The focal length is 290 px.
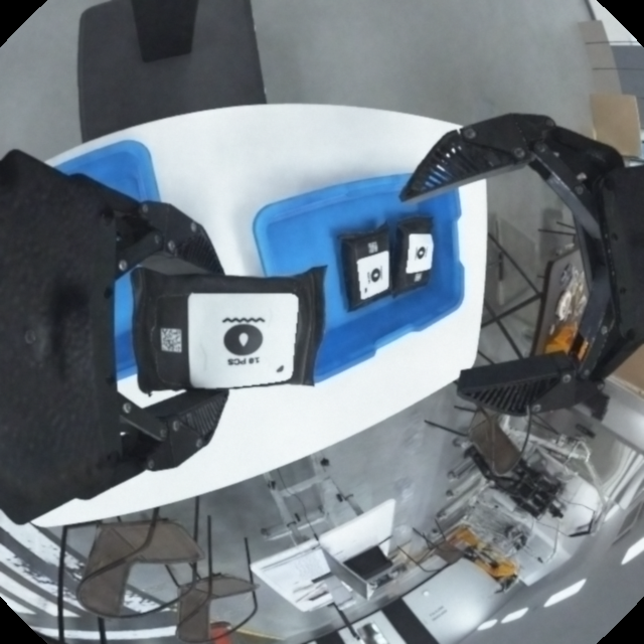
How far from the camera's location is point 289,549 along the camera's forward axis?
78.2 cm

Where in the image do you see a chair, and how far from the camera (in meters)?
(140, 539), 0.843 meters

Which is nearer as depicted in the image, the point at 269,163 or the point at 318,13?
the point at 269,163

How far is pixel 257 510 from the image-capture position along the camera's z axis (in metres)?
1.644

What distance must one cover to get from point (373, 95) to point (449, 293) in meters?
1.162

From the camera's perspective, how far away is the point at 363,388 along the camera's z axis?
21.39 inches

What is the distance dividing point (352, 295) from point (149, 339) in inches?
12.20

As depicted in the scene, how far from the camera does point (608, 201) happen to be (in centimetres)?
7.1

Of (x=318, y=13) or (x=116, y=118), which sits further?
(x=318, y=13)

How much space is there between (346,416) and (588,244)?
0.507 meters

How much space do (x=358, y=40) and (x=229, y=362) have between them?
1566 mm

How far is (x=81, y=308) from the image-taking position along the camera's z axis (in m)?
0.055

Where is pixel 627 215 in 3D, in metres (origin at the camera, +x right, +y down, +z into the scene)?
(0.128, -0.044, 0.067)

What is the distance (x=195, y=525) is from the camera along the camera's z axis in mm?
1194

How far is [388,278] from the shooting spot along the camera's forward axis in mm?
438

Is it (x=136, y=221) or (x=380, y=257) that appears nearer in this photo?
(x=136, y=221)

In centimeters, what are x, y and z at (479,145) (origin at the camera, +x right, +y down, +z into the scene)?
(7.3, -8.2, 10.4)

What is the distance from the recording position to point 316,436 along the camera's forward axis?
21.04 inches

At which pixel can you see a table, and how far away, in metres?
(360, 529), 0.912 metres

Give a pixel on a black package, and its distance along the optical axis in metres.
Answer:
(267, 337), 0.167 metres
